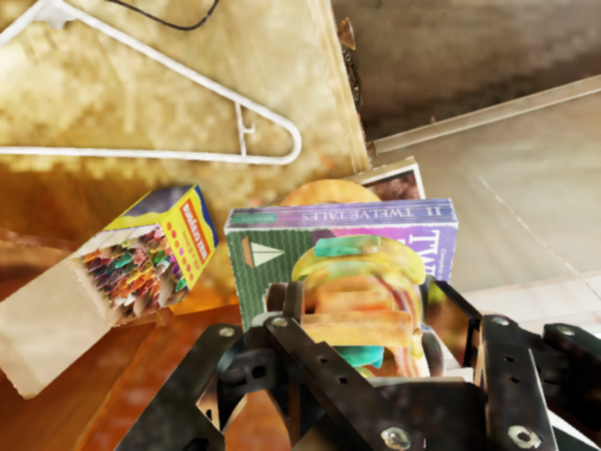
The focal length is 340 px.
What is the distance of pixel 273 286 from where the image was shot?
200 mm

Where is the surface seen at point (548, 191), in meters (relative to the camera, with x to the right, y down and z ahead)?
(0.387, -0.053, 0.531)

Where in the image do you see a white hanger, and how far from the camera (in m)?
(54, 16), 0.284 m

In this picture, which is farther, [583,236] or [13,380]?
[583,236]

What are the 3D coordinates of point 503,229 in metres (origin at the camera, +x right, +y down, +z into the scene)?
(0.290, 0.006, 0.486)

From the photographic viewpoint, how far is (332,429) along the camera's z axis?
0.258 ft

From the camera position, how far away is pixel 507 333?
0.113 metres

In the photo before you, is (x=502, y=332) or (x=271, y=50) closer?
(x=502, y=332)

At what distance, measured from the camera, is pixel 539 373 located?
0.368 feet

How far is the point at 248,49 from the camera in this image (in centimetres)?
28.4

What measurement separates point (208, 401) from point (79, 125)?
1.127 ft

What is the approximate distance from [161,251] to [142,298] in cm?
4.7

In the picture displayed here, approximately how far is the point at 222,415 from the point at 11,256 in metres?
0.435

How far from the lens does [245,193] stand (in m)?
0.349

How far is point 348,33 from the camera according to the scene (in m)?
0.355

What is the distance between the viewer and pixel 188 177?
0.348 metres

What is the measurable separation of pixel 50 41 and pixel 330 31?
9.64 inches

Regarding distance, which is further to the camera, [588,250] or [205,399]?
[588,250]
